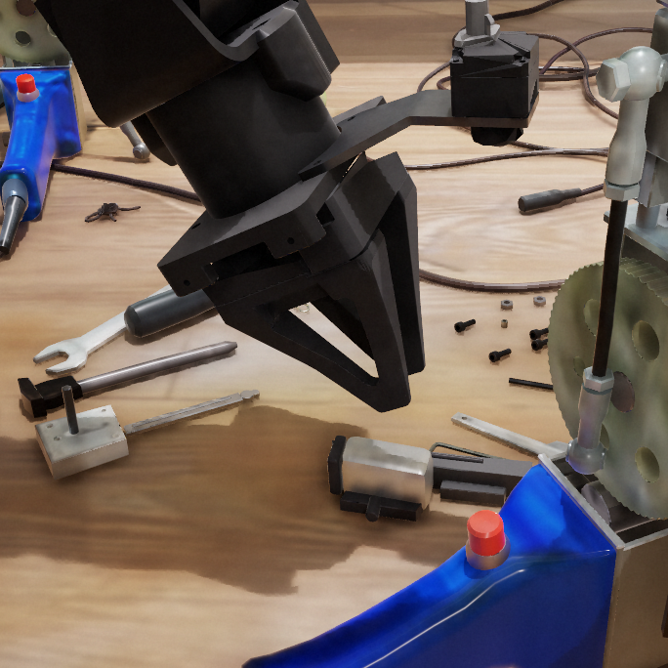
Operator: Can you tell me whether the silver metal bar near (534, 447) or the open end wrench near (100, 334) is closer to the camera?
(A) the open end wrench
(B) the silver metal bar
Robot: B
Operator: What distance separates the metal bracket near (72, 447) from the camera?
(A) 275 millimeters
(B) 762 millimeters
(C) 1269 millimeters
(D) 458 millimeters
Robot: D
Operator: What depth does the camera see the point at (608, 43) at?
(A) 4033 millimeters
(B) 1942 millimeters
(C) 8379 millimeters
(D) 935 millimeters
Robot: D
